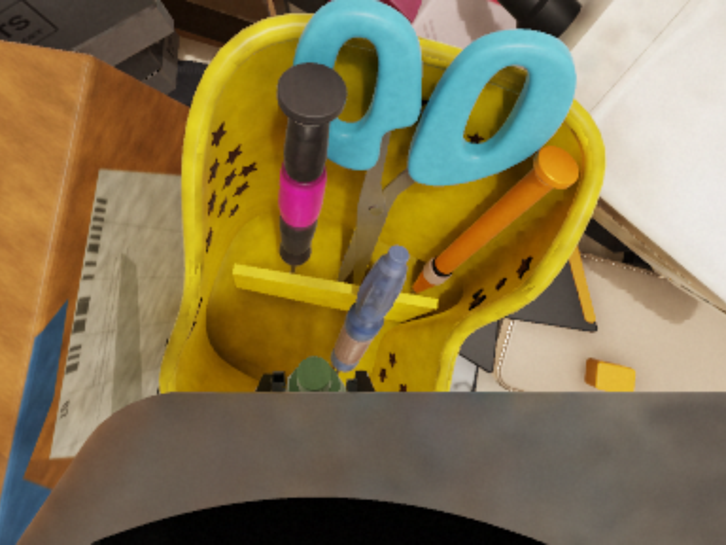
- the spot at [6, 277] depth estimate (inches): 5.7
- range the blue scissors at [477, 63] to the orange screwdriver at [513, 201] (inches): 2.0
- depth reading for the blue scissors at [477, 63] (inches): 4.9
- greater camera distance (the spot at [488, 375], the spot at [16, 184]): spot at [488, 375]
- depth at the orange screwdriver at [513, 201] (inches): 6.3
